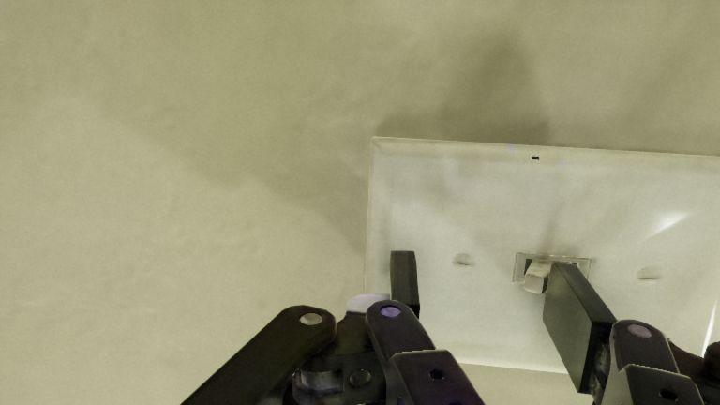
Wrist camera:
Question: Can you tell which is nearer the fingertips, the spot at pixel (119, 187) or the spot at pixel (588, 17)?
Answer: The spot at pixel (588, 17).

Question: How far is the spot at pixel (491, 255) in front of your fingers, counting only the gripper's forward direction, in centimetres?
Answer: Roughly 0.9 cm.

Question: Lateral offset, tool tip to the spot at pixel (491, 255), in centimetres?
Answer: Looks like 0.5 cm right.

